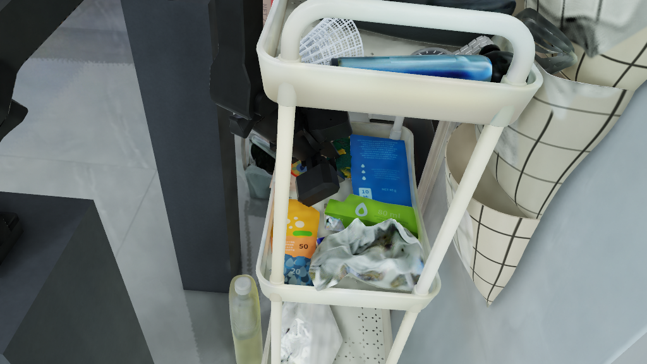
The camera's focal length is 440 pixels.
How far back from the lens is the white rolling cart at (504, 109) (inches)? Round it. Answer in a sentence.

The depth is 14 inches.

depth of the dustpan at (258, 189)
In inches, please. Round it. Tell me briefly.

About 60 inches from the camera.

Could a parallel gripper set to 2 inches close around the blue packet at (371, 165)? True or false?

False.

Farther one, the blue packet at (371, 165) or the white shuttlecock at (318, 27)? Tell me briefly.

The blue packet, by depth.

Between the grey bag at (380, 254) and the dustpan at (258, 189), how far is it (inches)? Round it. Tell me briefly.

39 inches

